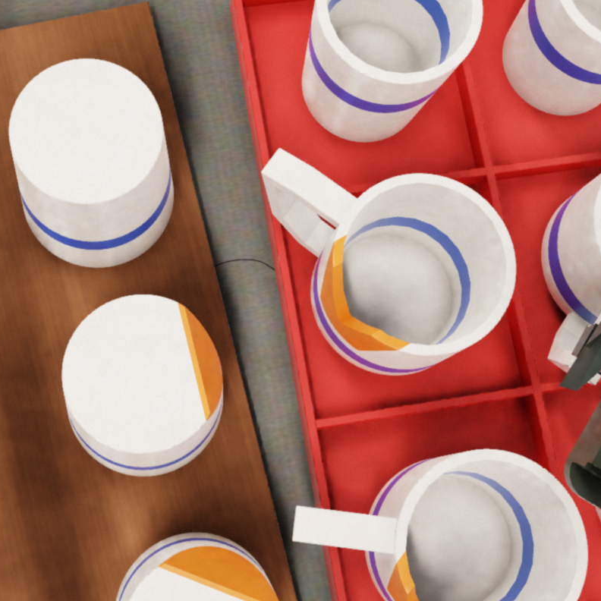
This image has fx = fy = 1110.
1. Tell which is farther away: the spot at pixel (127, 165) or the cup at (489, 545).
The cup at (489, 545)
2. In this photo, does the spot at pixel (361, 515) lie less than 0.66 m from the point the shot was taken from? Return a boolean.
True
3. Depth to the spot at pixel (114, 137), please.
0.315 m
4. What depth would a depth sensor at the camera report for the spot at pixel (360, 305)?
0.382 m
